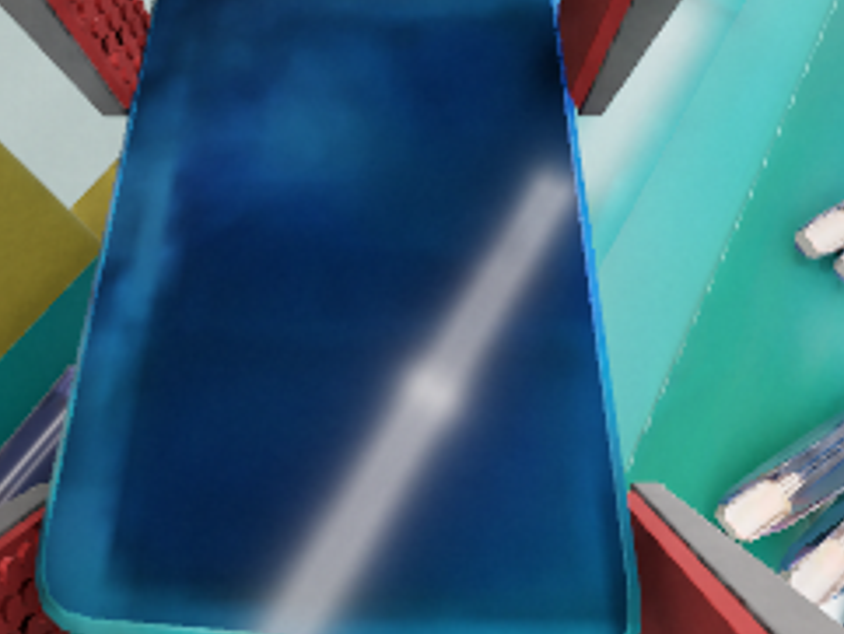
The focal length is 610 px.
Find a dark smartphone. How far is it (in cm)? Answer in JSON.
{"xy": [453, 450], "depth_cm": 8.7}
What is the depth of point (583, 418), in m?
0.09
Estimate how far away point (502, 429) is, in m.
0.09
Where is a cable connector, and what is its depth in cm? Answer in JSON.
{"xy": [842, 450], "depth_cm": 31.6}
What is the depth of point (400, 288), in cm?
9.6
